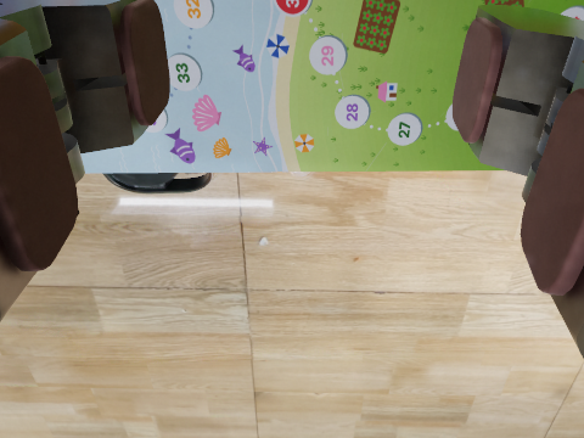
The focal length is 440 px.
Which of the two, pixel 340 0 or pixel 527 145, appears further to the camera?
pixel 340 0

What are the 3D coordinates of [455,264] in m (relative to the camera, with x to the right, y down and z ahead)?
(0.256, 0.071, 0.677)

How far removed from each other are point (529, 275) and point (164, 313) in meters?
0.602

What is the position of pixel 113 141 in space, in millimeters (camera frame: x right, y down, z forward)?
(-45, -19, 115)

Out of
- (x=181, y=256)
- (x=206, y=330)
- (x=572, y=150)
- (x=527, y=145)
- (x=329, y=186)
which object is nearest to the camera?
(x=572, y=150)

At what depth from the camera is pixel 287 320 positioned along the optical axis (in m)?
0.760

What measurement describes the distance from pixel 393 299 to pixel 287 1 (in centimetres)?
57.7

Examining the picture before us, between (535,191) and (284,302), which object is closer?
(535,191)

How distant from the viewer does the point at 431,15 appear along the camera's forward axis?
22.9cm

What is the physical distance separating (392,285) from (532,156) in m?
0.623

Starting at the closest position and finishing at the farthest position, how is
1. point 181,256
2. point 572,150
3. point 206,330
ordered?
point 572,150
point 181,256
point 206,330

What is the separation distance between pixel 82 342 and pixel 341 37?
0.769 metres

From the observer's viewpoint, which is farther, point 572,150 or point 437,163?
point 437,163

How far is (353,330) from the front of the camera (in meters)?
0.766

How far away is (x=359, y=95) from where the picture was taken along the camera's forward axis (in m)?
0.254

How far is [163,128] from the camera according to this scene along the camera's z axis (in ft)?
0.896

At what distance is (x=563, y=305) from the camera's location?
65 millimetres

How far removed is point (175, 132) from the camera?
0.274 meters

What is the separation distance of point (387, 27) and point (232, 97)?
0.311ft

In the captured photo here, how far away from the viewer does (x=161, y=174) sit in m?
0.433

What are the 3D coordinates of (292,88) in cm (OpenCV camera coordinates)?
(0.1, -7.5, 25.5)

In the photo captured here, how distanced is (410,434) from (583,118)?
100.9 centimetres

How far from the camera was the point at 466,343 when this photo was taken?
0.770 m
